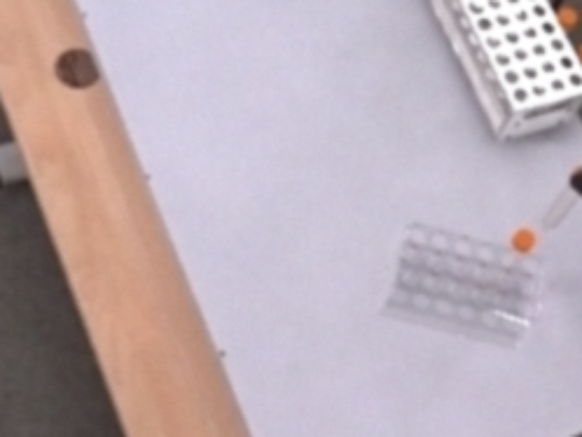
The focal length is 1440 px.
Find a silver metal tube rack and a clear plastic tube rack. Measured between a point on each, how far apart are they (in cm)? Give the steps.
Silver metal tube rack: at (487, 29), depth ≈ 163.1 cm
Clear plastic tube rack: at (492, 309), depth ≈ 141.5 cm
Offset in the image plane ≈ 27.5 cm
Depth offset = 163.1 − 141.5 = 21.6 cm
Distance = √(offset in the image plane² + depth offset²) = √(27.5² + 21.6²) = 35.0 cm
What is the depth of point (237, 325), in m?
1.410
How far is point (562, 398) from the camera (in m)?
1.463
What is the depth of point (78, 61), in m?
1.538
